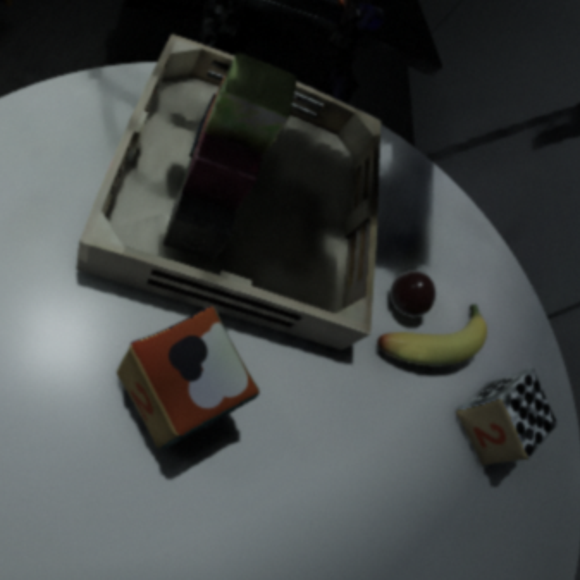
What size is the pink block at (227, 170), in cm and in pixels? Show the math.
Physical size ≈ 5.7 cm
Edges: (191, 158), (256, 181)
Apparent size = √((256 − 191)² + (181 − 158)²) = 69 px
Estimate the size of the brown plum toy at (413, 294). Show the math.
Physical size ≈ 5.1 cm
Edges: (413, 270), (413, 316)
Apparent size = 316 − 270 = 46 px
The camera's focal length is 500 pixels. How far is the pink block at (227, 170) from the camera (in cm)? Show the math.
Distance from the camera = focal length × physical size / apparent size = 500 × 5.7 / 69 = 41.3 cm
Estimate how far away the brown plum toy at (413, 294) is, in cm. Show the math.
Distance from the camera = focal length × physical size / apparent size = 500 × 5.1 / 46 = 55.4 cm
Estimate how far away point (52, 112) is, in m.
0.461
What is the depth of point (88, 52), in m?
1.353
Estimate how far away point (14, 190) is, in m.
0.424
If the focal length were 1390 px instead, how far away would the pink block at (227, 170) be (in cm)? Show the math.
Distance from the camera = focal length × physical size / apparent size = 1390 × 5.7 / 69 = 114.8 cm
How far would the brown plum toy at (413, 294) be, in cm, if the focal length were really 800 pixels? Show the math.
Distance from the camera = focal length × physical size / apparent size = 800 × 5.1 / 46 = 88.7 cm
